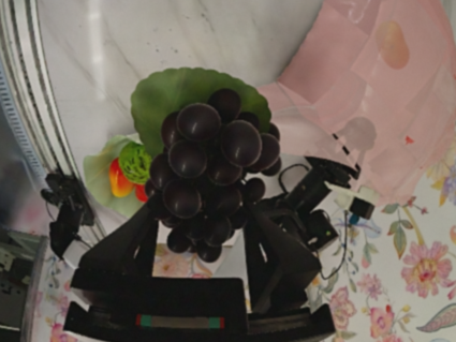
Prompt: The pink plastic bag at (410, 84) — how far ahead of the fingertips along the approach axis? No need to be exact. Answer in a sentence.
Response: Depth-wise, along the approach, the pink plastic bag lies in front of the fingers by 2 inches.

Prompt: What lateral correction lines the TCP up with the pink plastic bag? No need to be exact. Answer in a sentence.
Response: The side offset from the fingertips to the pink plastic bag works out to 8 inches to the right.

